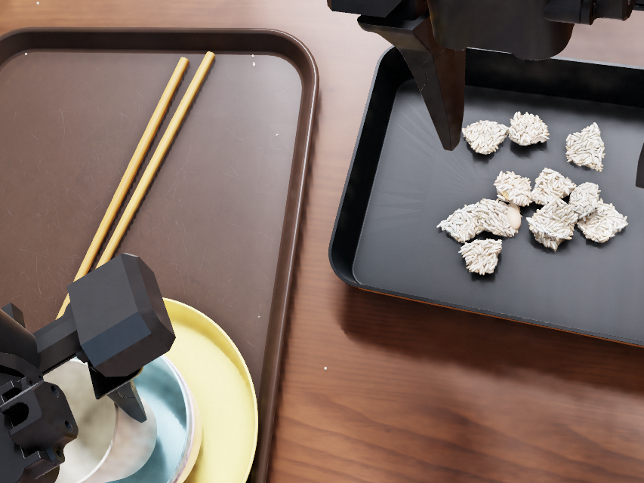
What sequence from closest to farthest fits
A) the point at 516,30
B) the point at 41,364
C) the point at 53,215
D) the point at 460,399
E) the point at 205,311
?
the point at 516,30 < the point at 41,364 < the point at 460,399 < the point at 205,311 < the point at 53,215

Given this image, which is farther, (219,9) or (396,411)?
(219,9)

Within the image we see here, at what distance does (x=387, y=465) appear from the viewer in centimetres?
55.8

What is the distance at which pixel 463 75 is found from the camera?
0.398 meters

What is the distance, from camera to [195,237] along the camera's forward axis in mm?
629

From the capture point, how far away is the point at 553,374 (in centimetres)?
55.3

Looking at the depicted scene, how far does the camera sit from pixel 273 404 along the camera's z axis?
1.854 feet

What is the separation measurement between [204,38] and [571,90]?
285 millimetres

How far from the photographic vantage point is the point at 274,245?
2.016 feet

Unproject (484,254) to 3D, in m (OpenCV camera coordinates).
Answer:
(0.111, 0.009, 0.572)

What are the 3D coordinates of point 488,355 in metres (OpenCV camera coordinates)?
(0.112, 0.077, 0.565)

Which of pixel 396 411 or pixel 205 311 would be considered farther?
pixel 205 311

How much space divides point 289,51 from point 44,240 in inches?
9.46

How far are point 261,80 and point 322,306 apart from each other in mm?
189

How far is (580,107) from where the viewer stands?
599 mm

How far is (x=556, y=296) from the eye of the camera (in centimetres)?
56.4

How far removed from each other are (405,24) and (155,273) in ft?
1.106
